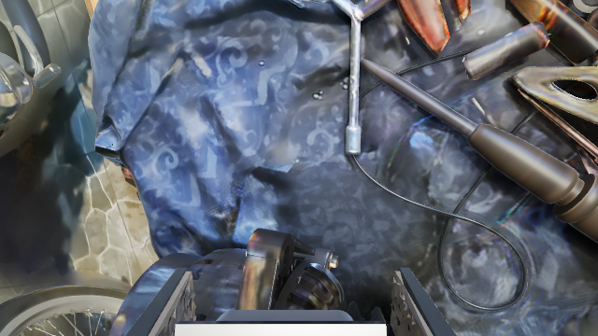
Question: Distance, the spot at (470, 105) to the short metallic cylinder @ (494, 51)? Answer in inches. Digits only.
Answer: 1.6

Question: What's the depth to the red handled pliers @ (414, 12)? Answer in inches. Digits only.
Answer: 8.8

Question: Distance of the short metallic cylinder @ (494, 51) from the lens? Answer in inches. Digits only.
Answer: 7.9

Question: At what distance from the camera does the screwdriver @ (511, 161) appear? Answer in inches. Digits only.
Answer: 8.4

